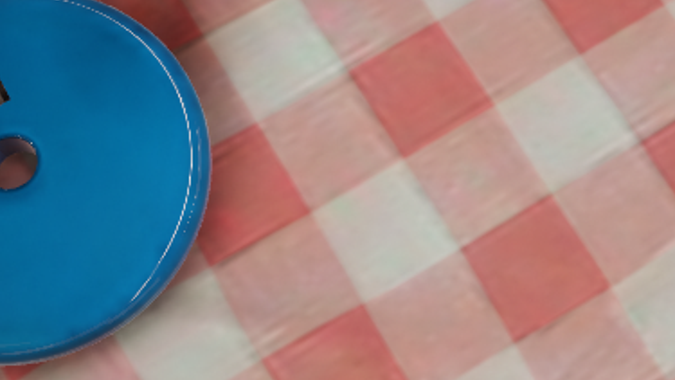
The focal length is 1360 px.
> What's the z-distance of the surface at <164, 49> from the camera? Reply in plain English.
Around 38.5cm.
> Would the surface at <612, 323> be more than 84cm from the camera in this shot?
Nope.
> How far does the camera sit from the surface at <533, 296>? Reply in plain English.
It's roughly 37.4cm from the lens.
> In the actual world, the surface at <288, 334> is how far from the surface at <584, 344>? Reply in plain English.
Best guess: 8.0cm.
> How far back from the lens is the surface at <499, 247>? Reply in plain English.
Its depth is about 37.9cm.
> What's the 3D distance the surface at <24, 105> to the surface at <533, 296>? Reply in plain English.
approx 15.0cm
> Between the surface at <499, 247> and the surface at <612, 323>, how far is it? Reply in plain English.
approx 3.7cm
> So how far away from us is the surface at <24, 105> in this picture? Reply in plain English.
Around 38.0cm.
